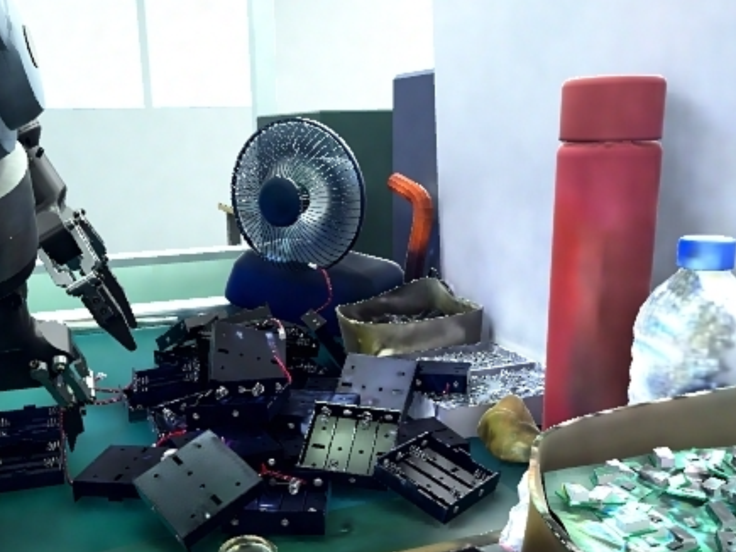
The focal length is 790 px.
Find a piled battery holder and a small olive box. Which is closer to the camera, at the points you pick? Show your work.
Piled battery holder: at (258, 391), depth: about 60.4 cm
Small olive box: at (413, 317), depth: about 86.8 cm
Compare the depths: 60.4 < 86.8
Closer to the camera: piled battery holder
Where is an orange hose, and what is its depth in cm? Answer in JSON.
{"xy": [418, 198], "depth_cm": 88.8}
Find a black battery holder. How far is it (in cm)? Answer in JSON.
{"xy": [104, 466], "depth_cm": 54.3}
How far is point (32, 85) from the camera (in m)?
0.345
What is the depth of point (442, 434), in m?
0.585
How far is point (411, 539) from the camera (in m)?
0.470
